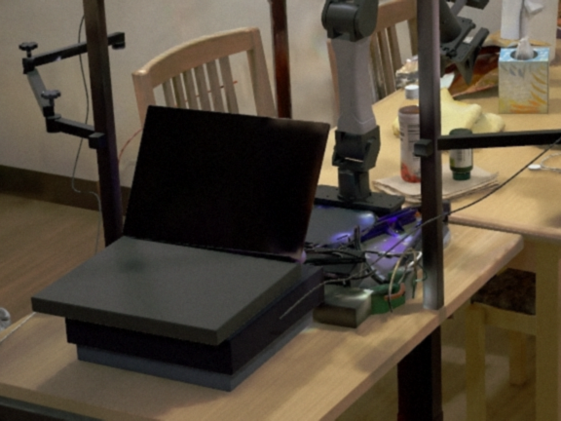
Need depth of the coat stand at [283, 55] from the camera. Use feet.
It's about 16.7 ft away.
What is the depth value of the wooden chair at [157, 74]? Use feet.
The camera is 14.9 ft from the wooden chair at [157, 74].
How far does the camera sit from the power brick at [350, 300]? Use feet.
10.7 ft, roughly.
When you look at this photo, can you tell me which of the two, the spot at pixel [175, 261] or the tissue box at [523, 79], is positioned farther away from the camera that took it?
The tissue box at [523, 79] is farther.
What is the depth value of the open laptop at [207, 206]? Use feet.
Depth: 10.7 ft.
